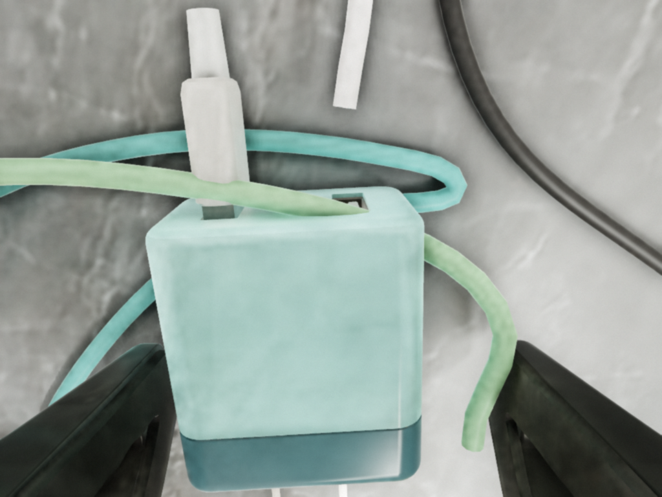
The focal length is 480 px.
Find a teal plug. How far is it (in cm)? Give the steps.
Location: (292, 367)
Endpoints: (164, 351), (422, 338)
Size in the image = √((422 - 164)² + (351 - 338)²) = 258 px
Real size ≈ 3.8 cm
Distance = focal length · real size / size in the image = 480 · 3.8 / 258 = 7.1 cm
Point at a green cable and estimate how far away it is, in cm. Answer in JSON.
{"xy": [241, 188], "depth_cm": 6.7}
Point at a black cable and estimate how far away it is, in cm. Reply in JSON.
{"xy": [518, 153], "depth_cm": 8.5}
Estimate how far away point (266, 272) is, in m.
0.065
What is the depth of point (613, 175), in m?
0.089
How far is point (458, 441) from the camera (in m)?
0.108
